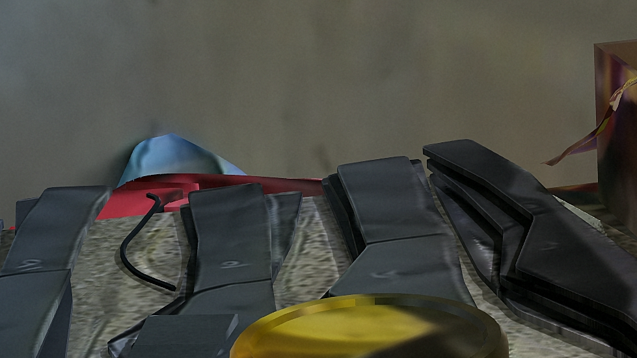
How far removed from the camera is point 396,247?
2.752 feet

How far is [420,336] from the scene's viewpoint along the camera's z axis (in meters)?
0.570

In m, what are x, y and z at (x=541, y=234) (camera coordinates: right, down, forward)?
(0.075, 0.019, 0.843)

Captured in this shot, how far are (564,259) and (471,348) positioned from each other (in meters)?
0.261

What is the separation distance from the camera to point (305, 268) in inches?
33.99

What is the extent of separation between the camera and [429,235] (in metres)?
0.849

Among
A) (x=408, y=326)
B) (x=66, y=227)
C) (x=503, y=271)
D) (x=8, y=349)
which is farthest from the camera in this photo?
(x=66, y=227)

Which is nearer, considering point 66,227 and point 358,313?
point 358,313

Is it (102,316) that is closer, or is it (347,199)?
(102,316)

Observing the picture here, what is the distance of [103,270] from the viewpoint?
0.874 metres

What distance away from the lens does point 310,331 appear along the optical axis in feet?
1.895

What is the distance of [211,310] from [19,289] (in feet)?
0.217

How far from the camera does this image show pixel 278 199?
3.048 ft

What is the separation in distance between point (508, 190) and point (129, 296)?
143mm

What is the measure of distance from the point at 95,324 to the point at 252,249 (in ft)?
0.222

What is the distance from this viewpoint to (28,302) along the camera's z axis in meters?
0.809

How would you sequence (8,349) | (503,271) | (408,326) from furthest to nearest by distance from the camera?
(503,271), (8,349), (408,326)

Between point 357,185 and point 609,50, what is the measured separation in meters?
0.104

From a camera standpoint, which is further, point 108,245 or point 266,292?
point 108,245

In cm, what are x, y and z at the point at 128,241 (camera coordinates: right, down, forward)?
(-6.8, 2.2, 89.4)

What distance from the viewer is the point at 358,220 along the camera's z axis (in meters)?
0.872

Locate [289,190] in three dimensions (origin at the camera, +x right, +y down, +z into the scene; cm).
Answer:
(-1.4, 0.6, 125.9)

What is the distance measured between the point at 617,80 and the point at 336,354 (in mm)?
362
